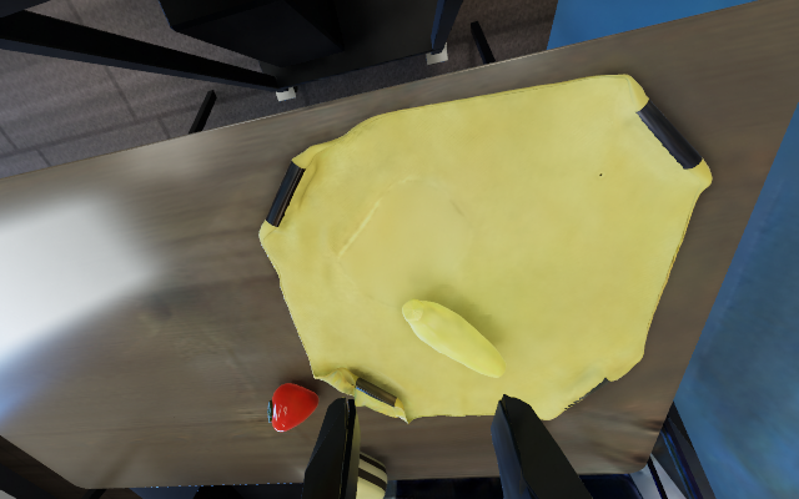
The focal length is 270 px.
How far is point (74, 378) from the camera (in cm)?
29.6
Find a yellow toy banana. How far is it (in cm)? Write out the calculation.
Pixel: (461, 343)
Edge pixels: (443, 354), (466, 320)
Span in pixels = √((466 − 443)² + (354 − 320)²) = 41 px
Real span ≈ 3.0 cm
Depth = focal length × real span ÷ span in pixels = 270 × 3.0 ÷ 41 = 19.8 cm
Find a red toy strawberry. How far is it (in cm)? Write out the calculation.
Pixel: (286, 414)
Edge pixels: (275, 391), (304, 420)
Span in pixels = √((304 − 275)² + (420 − 391)²) = 41 px
Real span ≈ 3.9 cm
Depth = focal length × real span ÷ span in pixels = 270 × 3.9 ÷ 41 = 25.7 cm
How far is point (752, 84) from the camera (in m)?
0.14
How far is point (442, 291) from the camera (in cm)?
21.3
